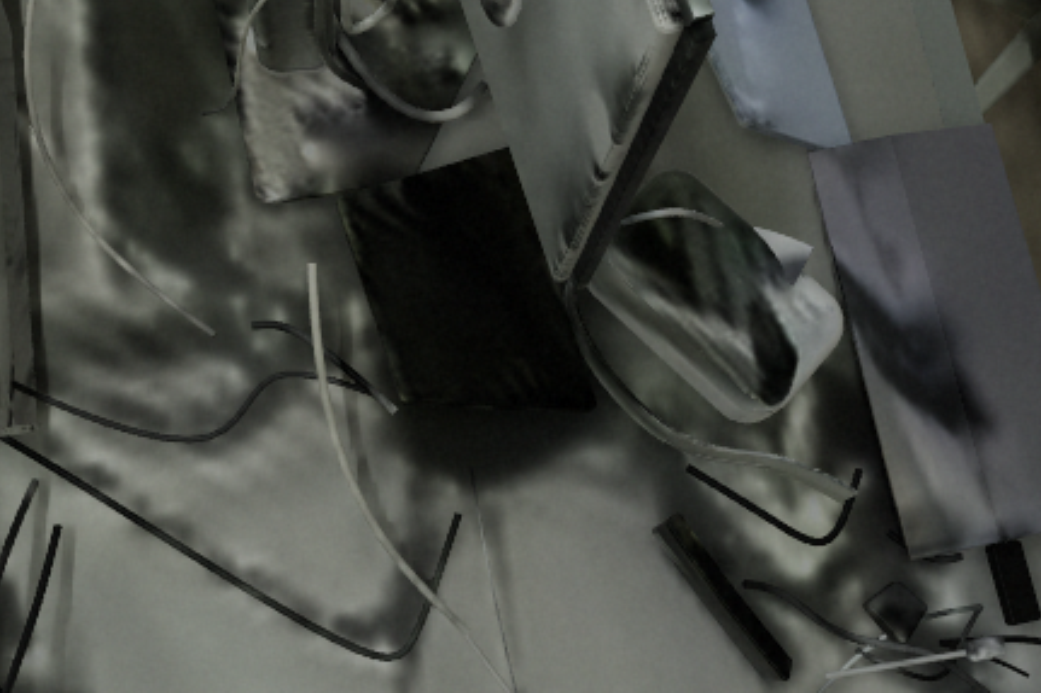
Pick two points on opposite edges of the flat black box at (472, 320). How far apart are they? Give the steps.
Physical size ≈ 18.1 cm
Edges: (422, 171), (502, 409)
Size in the image = √((502 − 422)² + (409 − 171)²) = 251 px
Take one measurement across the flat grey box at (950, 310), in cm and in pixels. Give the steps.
Physical size ≈ 30.3 cm
Edges: (906, 133), (1008, 540)
Size in the image = √((1008 − 906)² + (540 − 133)²) = 420 px
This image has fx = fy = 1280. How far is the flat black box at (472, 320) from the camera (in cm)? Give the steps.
Depth = focal length × physical size / size in the image = 1280 × 18.1 / 251 = 92.3 cm
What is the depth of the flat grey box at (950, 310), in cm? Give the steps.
Depth = focal length × physical size / size in the image = 1280 × 30.3 / 420 = 92.3 cm
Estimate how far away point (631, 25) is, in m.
0.535
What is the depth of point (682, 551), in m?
0.853
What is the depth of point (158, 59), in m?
0.927
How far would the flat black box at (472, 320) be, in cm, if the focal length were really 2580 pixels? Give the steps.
Depth = focal length × physical size / size in the image = 2580 × 18.1 / 251 = 186.0 cm
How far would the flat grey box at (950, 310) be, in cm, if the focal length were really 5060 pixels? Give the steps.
Depth = focal length × physical size / size in the image = 5060 × 30.3 / 420 = 365.0 cm
